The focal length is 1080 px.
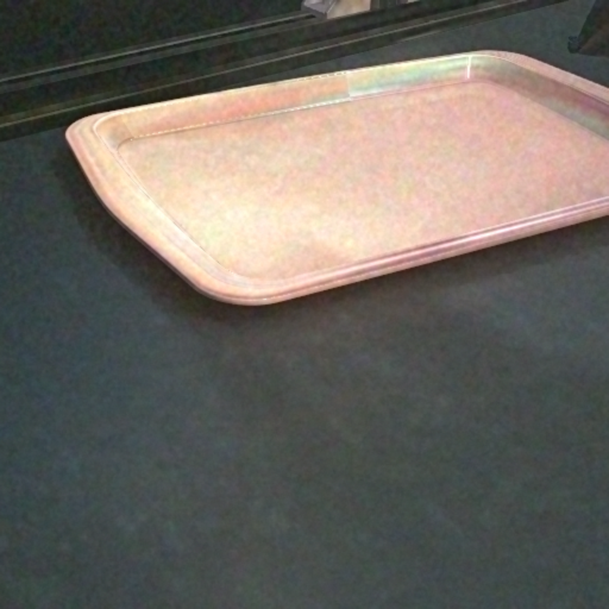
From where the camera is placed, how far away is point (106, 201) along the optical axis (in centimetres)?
35.5

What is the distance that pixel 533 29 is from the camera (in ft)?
1.84

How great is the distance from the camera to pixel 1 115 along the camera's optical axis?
1.385 ft

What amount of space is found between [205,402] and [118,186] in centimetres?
11.0

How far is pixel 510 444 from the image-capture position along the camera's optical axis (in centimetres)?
27.4

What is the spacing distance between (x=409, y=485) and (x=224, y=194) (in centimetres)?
15.8

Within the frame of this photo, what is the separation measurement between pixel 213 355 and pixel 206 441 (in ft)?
0.12

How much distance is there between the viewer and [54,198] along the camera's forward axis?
38.0cm

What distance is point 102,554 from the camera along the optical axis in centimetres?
23.6

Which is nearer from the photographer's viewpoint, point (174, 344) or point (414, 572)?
point (414, 572)

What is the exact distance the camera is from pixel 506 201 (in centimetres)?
38.6

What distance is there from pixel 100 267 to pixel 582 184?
7.12 inches

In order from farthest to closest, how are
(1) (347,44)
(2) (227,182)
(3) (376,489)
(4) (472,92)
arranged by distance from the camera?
(1) (347,44), (4) (472,92), (2) (227,182), (3) (376,489)

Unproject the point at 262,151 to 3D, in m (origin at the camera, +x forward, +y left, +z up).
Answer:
(0.415, 0.016, 0.059)

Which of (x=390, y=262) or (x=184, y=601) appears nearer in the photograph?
(x=184, y=601)

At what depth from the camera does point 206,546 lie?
0.786 ft

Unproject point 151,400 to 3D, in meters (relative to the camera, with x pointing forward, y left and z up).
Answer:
(0.284, 0.040, -0.025)
